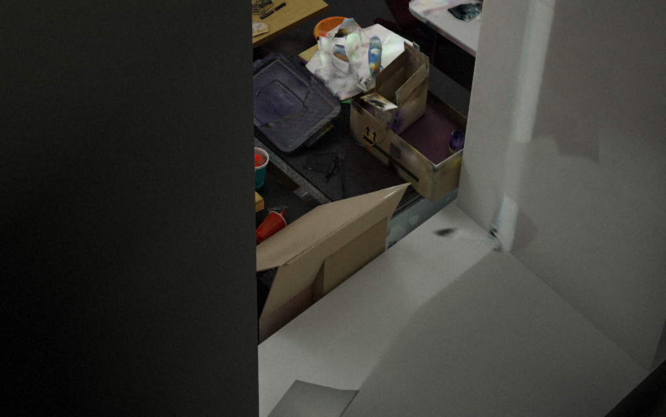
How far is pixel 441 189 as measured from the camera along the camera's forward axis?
4407 mm

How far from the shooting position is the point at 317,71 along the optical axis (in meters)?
4.681

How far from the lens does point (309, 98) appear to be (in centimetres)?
463.4

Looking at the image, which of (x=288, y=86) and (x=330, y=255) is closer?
(x=330, y=255)

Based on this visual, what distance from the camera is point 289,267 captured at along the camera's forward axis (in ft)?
12.907

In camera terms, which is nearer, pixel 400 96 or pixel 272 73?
pixel 400 96

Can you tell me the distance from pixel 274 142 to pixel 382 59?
490mm

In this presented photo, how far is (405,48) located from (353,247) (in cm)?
69.8

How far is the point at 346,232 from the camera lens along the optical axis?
4.076m

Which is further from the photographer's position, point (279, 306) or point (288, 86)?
point (288, 86)

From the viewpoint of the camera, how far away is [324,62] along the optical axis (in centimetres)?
469.8

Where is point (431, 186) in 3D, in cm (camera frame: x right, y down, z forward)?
(31.1, -6.9, 437.3)

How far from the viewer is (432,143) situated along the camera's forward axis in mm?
4437

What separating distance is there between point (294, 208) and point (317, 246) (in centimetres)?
55.2

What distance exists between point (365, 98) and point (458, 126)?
0.340 metres

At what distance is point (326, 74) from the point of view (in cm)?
467.1

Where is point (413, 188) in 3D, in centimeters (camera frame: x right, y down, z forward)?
(26.1, -6.4, 446.0)
